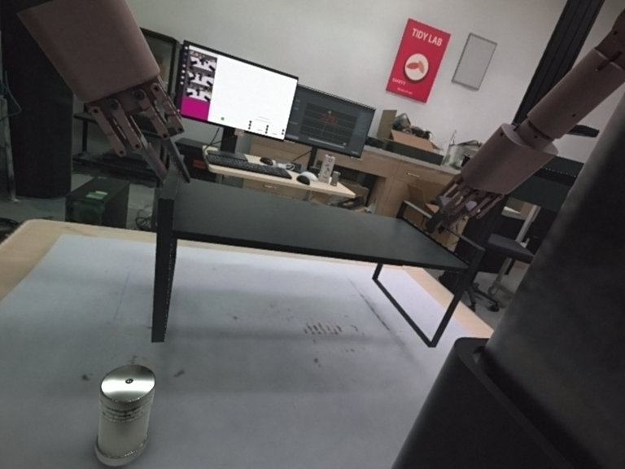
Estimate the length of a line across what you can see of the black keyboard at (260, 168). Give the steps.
True size ~ 43.3 cm
Opposite edges: (206, 158), (291, 175)
Apparent size = sqrt((291 - 206)**2 + (175 - 158)**2) = 87 px
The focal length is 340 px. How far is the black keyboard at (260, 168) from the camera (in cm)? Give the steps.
Depth = focal length * true size / apparent size = 340 * 43.3 / 87 = 169.2 cm
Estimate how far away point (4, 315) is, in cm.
42.1
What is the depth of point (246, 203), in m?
0.494
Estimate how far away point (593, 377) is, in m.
0.107
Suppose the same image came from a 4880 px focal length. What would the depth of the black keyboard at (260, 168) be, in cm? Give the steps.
Depth = focal length * true size / apparent size = 4880 * 43.3 / 87 = 2428.8 cm
